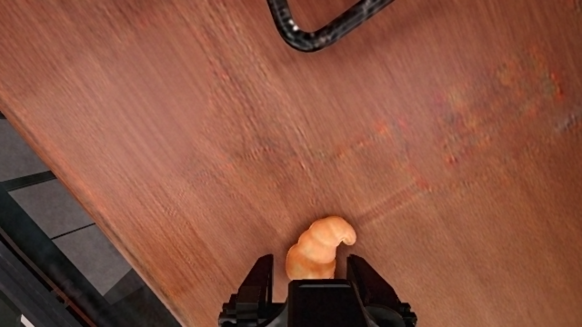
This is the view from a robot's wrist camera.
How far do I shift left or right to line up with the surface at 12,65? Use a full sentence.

Centering the tool tip on the surface at 12,65 calls for a sideways translation of 19.4 cm to the left.

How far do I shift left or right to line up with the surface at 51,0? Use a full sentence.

Centering the tool tip on the surface at 51,0 calls for a sideways translation of 16.1 cm to the left.

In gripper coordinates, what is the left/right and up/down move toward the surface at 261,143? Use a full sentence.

The in-plane displacement from the gripper axis to the surface at 261,143 amounts to 3.3 cm to the left and 8.6 cm up.

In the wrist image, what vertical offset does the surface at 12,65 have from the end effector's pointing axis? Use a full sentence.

Viewed through the wrist-mounted camera, the surface at 12,65 is displaced vertically from the gripper's boresight by 13.6 cm up.

